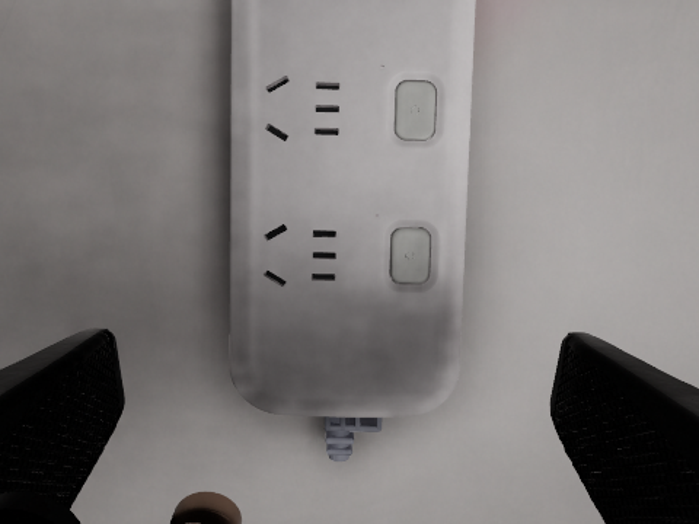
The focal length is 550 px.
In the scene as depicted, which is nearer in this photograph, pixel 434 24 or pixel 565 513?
pixel 434 24

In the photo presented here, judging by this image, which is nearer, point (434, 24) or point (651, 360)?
point (434, 24)

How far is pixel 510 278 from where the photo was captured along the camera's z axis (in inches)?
7.57

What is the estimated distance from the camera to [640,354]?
19.6 centimetres

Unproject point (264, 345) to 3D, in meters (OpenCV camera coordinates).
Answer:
(-0.025, 0.025, 0.163)

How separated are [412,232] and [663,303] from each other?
10.1cm

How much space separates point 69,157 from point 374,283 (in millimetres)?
112

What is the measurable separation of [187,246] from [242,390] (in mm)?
55

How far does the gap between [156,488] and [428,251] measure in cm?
12.9

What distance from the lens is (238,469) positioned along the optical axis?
0.642ft

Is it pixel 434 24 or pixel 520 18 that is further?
pixel 520 18

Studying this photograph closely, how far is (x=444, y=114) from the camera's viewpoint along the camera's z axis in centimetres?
15.8

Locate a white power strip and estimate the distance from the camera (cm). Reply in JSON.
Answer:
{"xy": [373, 205], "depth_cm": 16.0}

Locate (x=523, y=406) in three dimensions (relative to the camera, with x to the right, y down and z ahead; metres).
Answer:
(0.062, 0.052, 0.196)

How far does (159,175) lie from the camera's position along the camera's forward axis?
0.19 m

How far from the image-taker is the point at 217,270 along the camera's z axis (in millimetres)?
189

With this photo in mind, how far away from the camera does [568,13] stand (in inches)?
7.27

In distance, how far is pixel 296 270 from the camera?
161 mm
